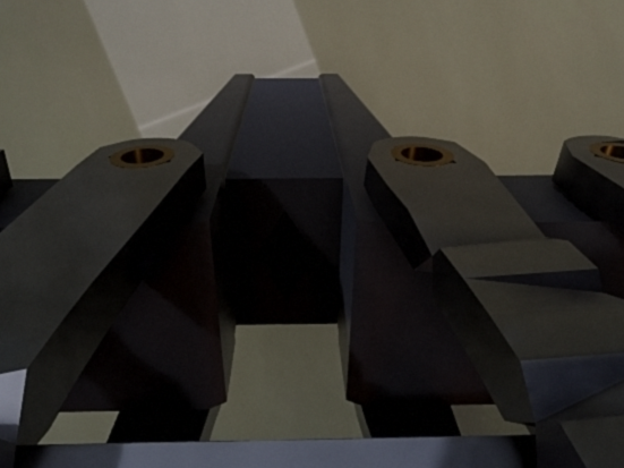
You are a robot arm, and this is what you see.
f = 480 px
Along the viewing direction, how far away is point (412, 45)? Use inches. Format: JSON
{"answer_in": 6.3}
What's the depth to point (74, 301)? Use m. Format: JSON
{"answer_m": 0.026}
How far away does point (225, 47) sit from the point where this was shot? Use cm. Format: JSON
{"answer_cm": 15.5}
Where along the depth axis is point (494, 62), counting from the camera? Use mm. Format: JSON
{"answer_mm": 163}
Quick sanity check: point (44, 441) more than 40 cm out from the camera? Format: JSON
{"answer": false}
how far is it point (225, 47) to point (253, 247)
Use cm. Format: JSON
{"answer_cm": 11.6}
